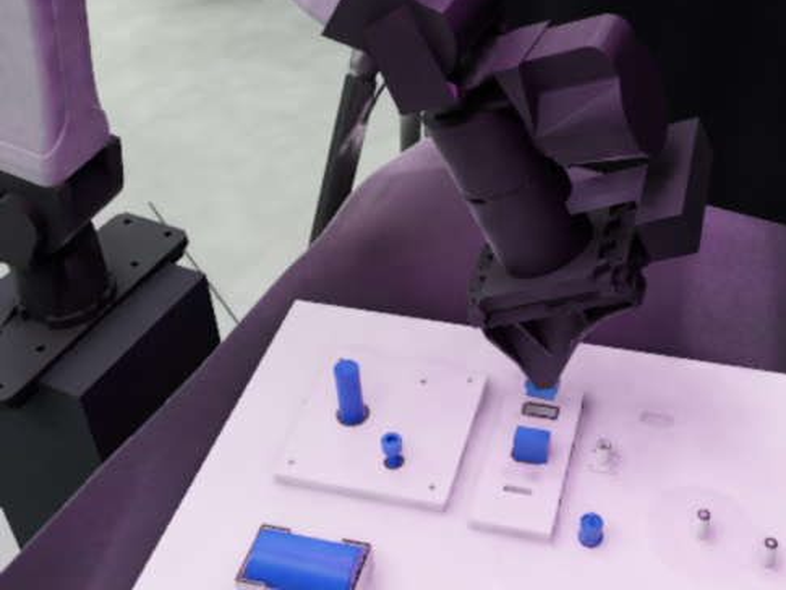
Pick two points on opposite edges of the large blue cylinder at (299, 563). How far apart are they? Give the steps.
Actual size ≈ 5.9 cm
Endpoints: (251, 554), (354, 575)
Size in the image = √((354 − 251)² + (575 − 554)²) = 105 px
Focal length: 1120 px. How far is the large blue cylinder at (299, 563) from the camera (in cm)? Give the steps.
Distance = focal length × actual size / size in the image = 1120 × 5.9 / 105 = 62.9 cm
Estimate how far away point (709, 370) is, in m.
0.764
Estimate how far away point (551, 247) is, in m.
0.609
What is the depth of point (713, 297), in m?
0.834
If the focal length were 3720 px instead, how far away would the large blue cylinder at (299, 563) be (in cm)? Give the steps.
Distance = focal length × actual size / size in the image = 3720 × 5.9 / 105 = 209.0 cm
